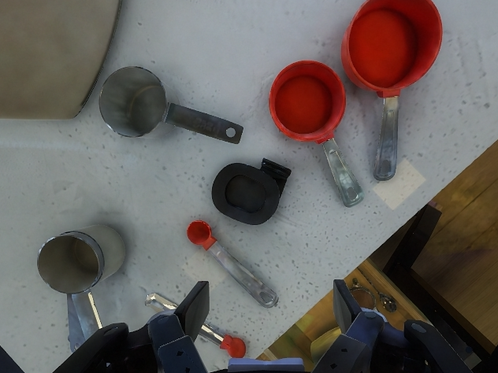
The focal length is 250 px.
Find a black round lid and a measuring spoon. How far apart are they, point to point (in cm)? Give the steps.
Black round lid: at (256, 204), depth: about 23.3 cm
Measuring spoon: at (196, 232), depth: about 24.6 cm
Gap in the image plane: about 6.7 cm
Depth gap = 24.6 - 23.3 = 1.3 cm
Total distance = sqrt(gap in the image plane^2 + depth gap^2) = sqrt(6.7^2 + 1.3^2) = 6.8 cm
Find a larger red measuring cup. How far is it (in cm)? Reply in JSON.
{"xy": [408, 38], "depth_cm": 22.0}
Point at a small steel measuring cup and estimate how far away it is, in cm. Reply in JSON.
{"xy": [113, 261], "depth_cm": 23.5}
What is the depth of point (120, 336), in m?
0.10
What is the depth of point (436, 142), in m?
0.23
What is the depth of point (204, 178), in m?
0.25
